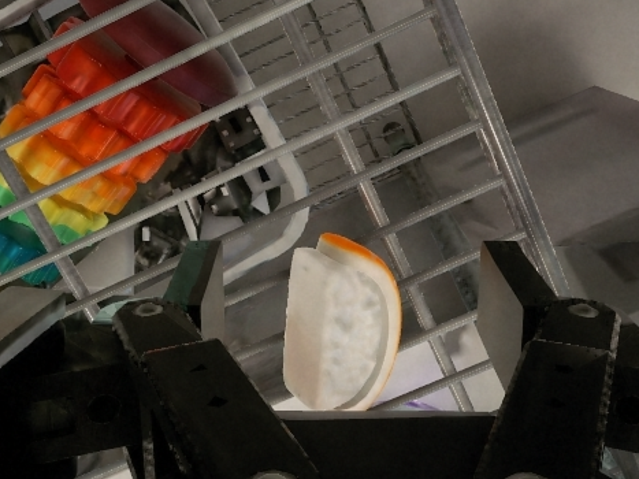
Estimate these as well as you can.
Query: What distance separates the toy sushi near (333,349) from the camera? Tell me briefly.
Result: Around 24.4 centimeters.
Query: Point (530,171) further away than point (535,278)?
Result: yes
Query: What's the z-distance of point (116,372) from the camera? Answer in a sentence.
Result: Its depth is about 12.4 centimeters.
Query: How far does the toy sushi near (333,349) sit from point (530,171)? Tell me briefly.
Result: Around 59.1 centimeters.
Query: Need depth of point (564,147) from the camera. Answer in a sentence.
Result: It's about 81.3 centimeters away.
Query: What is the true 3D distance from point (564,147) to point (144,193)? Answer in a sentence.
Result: They're about 42.6 centimeters apart.
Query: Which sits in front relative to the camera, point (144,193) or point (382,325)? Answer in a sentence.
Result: Point (382,325) is nearer the lens.
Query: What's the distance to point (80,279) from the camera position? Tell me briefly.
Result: Roughly 27.2 centimeters from the viewpoint.
